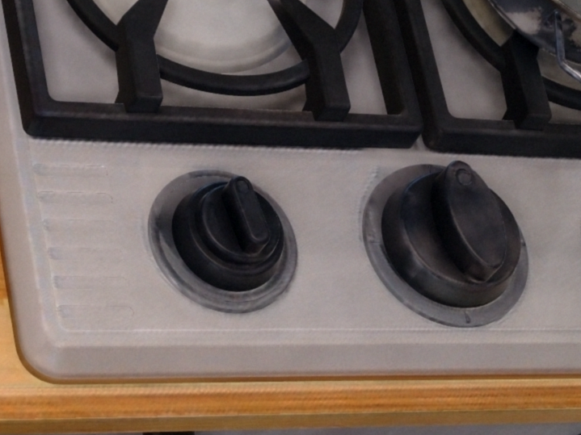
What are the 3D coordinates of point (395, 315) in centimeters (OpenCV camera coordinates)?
(3.3, 3.1, 75.1)

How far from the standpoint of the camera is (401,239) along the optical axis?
75.3cm

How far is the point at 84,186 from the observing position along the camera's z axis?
2.385ft

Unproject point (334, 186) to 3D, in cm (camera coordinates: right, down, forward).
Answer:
(1.4, -1.0, 76.6)

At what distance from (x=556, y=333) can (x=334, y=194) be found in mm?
85

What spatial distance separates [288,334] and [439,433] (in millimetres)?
115

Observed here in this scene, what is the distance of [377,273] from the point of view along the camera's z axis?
755mm

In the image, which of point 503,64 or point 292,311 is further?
point 503,64

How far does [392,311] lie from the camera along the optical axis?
0.751 meters

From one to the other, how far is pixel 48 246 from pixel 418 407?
13.0cm

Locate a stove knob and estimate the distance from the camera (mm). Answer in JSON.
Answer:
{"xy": [246, 251], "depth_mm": 720}

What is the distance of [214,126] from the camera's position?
0.747 m

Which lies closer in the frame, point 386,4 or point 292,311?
point 292,311

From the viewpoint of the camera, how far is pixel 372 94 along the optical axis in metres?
0.791

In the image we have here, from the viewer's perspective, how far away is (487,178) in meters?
0.794

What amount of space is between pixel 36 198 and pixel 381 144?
124mm

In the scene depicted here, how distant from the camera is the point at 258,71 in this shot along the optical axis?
776 millimetres

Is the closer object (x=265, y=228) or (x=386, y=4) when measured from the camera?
(x=265, y=228)
